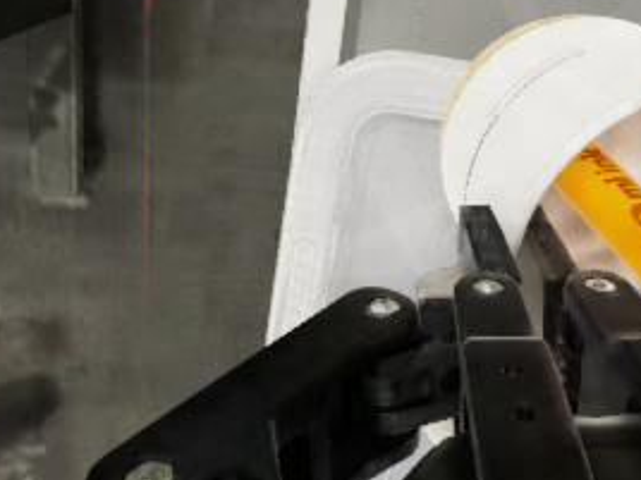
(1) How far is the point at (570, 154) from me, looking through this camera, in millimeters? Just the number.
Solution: 141
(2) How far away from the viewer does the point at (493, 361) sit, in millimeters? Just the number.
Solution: 100
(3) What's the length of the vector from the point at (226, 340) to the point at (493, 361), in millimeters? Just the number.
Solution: 1125
